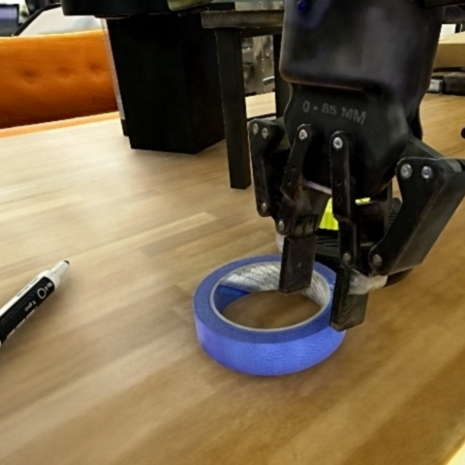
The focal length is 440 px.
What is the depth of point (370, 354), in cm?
27.6
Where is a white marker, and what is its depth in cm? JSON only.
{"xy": [30, 299], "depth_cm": 31.4}
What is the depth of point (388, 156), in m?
0.198
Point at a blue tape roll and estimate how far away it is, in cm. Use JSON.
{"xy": [230, 340], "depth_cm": 25.4}
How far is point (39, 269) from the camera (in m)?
0.379
